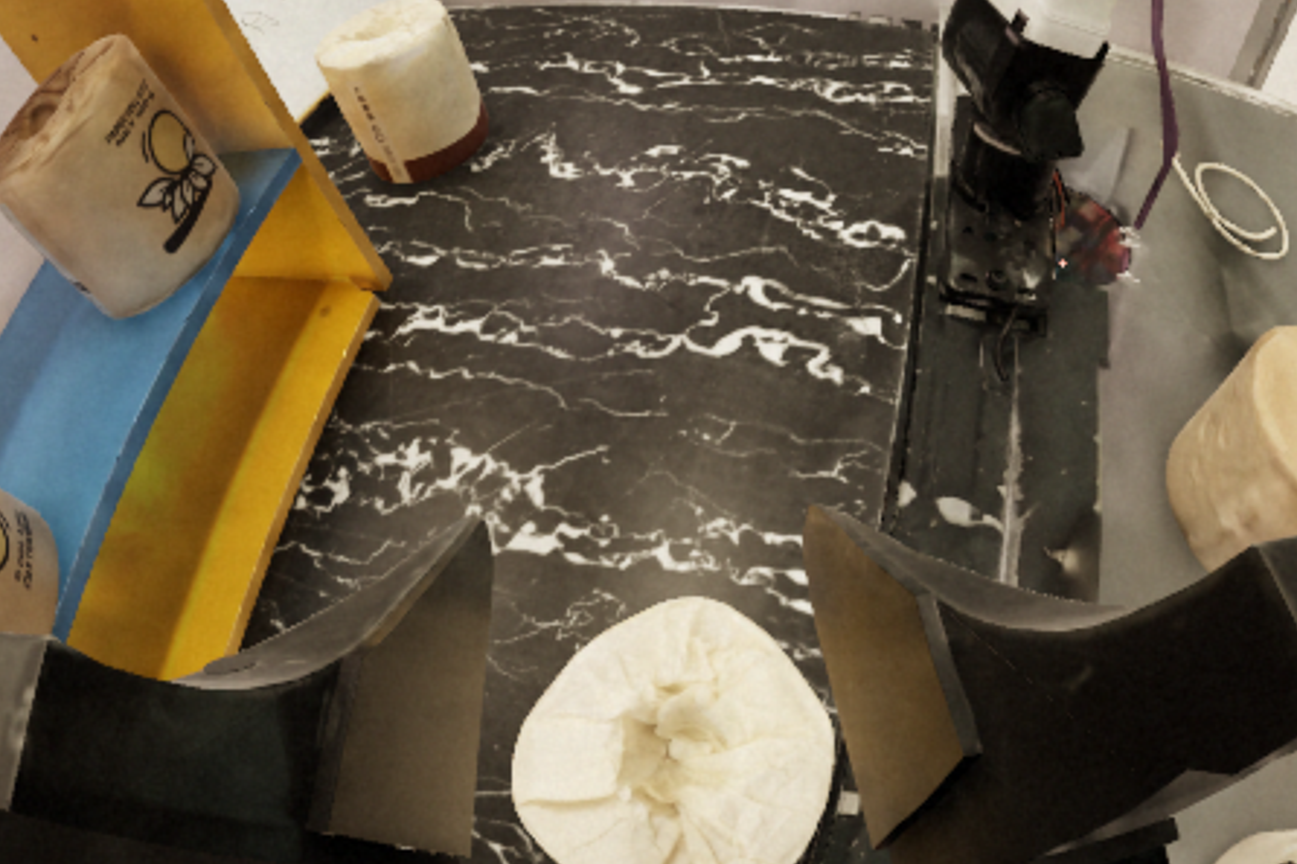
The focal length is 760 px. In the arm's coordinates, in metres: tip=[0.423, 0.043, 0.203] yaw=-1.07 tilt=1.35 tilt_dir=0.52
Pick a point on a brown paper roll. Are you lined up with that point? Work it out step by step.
Brown paper roll: pixel (91, 176)
Spot straight below the gripper: (701, 642)
Offset right in the image ≈ -0.249 m
Offset up in the image ≈ 0.195 m
Image right, in the arm's axes = (cos(yaw), sin(yaw)) = (cos(-1.07), sin(-1.07)) = (0.480, -0.877)
Image up, in the arm's axes = (-sin(yaw), cos(yaw)) = (0.877, 0.480)
Move = offset right * image right + offset up * image up = -0.249 * (0.480, -0.877) + 0.195 * (0.877, 0.480) = (0.051, 0.312) m
Target = tip + move = (0.423, 0.043) + (0.051, 0.312) = (0.474, 0.355) m
Length of the move = sqrt(0.051^2 + 0.312^2) = 0.316 m
Lined up (within 0.02 m)? 0.316 >= 0.02, so no
